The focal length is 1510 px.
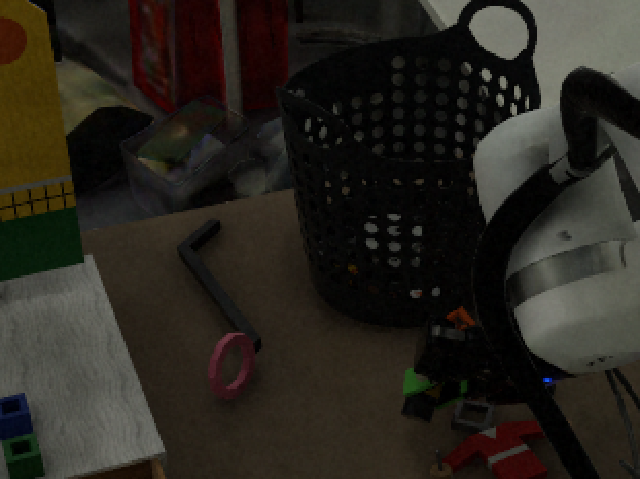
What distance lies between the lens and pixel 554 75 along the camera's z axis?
1.847 m

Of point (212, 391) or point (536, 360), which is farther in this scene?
point (212, 391)

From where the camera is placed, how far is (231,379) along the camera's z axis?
1.399 metres

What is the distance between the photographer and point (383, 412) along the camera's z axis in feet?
4.446

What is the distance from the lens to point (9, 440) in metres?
1.228

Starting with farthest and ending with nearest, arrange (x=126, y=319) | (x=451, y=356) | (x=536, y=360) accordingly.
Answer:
1. (x=126, y=319)
2. (x=451, y=356)
3. (x=536, y=360)

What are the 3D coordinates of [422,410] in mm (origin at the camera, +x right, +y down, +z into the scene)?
(87, 145, 1279)

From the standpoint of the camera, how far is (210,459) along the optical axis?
1313 millimetres

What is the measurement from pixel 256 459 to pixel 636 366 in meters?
0.365

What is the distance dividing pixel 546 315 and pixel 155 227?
2.269 ft

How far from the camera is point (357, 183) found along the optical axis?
1.350m

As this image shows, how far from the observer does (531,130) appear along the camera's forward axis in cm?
99.7

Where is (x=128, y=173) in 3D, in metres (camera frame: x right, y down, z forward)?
(-0.410, -0.141, 3.217)

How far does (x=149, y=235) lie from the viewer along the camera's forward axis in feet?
5.232

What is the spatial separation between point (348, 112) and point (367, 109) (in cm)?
2.1

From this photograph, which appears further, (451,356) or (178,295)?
(178,295)

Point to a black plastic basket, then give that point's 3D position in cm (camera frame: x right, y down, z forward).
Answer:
(344, 75), at (2.5, -16.7, 152.0)

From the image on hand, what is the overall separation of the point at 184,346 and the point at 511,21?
755 millimetres
